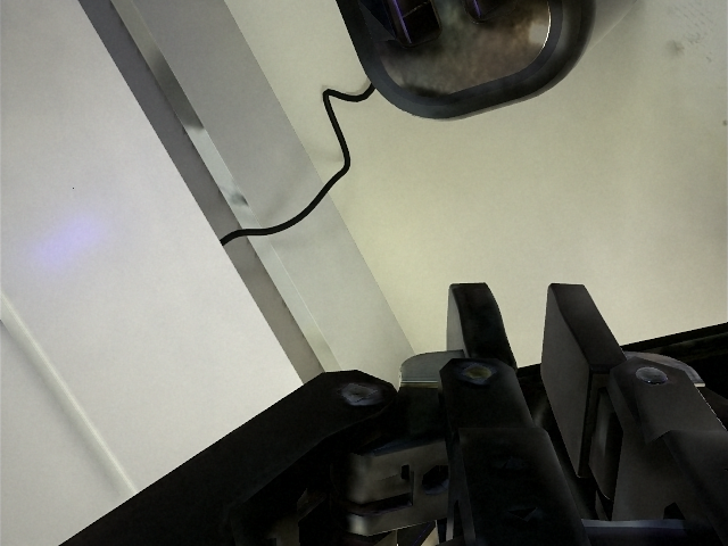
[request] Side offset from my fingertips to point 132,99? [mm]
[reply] 93mm left or so.
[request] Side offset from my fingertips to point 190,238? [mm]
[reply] 78mm left or so.
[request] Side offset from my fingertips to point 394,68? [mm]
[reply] 16mm left or so.
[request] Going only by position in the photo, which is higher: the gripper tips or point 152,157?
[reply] In the photo, point 152,157 appears higher than the gripper tips.
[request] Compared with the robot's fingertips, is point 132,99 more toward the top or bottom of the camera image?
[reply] Point 132,99 is nearer the top of the camera image than the robot's fingertips.
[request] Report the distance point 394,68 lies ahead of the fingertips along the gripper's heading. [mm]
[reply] 355mm along the approach axis.
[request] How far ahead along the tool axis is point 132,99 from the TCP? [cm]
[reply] Approx. 6.7cm.
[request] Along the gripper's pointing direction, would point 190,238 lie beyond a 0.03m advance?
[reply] yes
